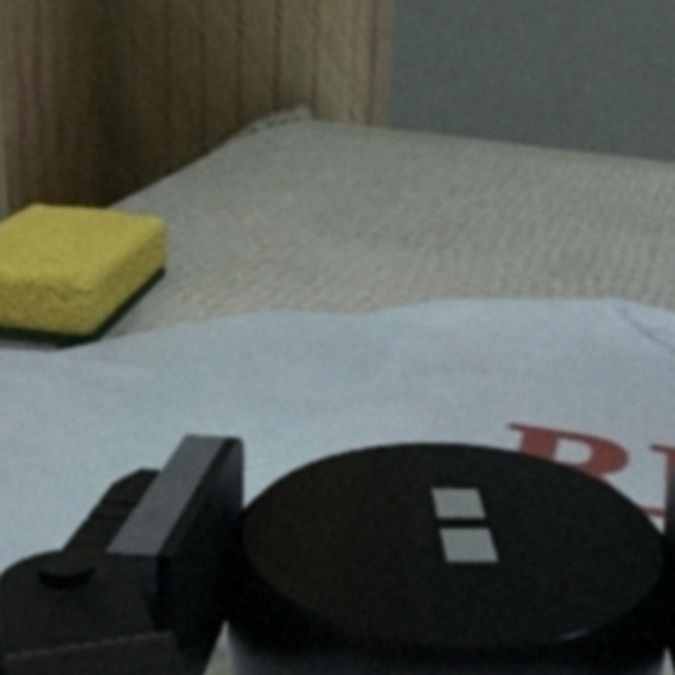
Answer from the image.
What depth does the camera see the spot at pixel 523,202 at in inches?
29.3 in
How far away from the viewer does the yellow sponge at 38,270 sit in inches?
19.1 in
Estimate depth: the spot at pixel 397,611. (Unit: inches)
5.1 in
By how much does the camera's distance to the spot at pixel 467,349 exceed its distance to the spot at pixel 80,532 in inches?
14.0 in
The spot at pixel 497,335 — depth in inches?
19.8 in
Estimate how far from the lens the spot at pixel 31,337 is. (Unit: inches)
19.4 in
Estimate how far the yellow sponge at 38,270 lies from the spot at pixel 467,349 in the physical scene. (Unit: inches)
6.8 in
